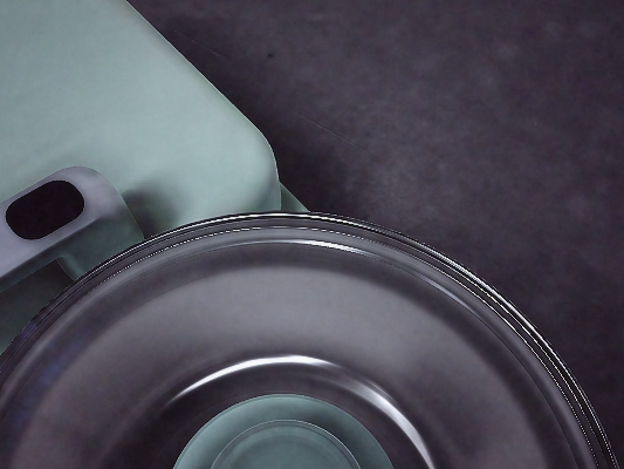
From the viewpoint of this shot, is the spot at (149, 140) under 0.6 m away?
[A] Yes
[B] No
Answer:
[A] Yes
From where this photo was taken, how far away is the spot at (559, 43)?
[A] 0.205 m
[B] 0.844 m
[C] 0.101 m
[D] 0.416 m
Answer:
[D] 0.416 m
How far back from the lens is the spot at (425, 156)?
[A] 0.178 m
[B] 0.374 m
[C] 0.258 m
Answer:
[B] 0.374 m
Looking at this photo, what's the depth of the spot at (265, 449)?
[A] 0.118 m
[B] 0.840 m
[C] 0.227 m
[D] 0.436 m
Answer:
[A] 0.118 m
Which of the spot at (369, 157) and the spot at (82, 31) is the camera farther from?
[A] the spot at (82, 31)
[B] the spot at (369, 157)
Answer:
[B] the spot at (369, 157)
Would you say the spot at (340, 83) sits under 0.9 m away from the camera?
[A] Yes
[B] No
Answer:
[A] Yes
